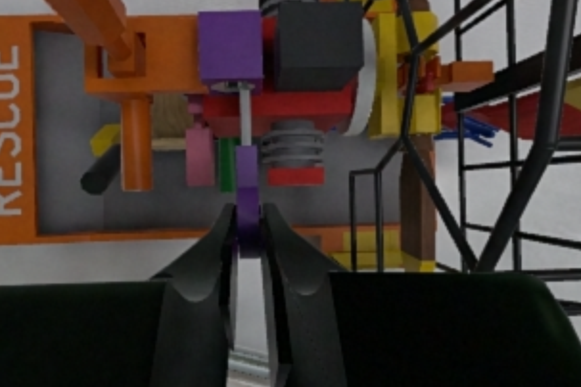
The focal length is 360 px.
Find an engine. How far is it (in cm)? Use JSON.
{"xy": [209, 58], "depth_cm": 13.6}
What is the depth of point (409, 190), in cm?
18.4
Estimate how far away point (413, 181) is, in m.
0.18
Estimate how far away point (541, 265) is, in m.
0.34
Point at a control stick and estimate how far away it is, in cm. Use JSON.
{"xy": [106, 161], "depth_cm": 22.3}
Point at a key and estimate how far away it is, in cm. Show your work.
Position in the image: (244, 204)
Opposite edges: (244, 80), (249, 258)
Span in pixels = sqrt((249 - 244)^2 + (258 - 80)^2) = 178 px
Real span ≈ 6.7 cm
Distance from the camera = focal length * real span / span in pixels = 360 * 6.7 / 178 = 13.6 cm
